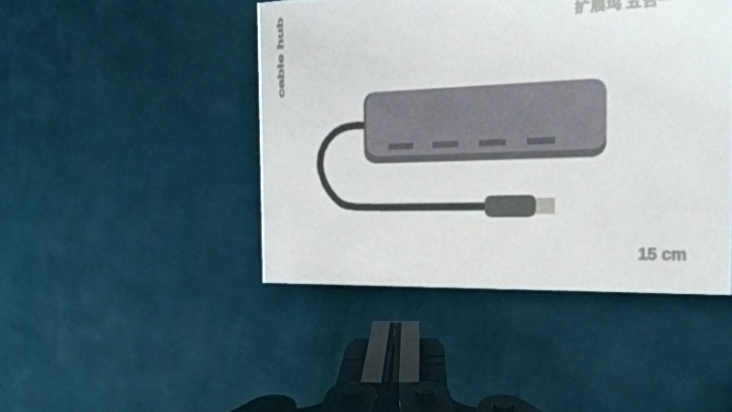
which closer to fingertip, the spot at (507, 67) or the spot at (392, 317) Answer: The spot at (392, 317)
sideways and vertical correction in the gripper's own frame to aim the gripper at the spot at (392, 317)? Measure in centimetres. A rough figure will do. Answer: 1cm to the left, 3cm down
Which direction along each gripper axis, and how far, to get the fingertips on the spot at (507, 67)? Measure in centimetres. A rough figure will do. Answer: 4cm to the right, 7cm up, 8cm forward
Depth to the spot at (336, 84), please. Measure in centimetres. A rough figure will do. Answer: 29cm
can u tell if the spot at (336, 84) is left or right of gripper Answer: Left
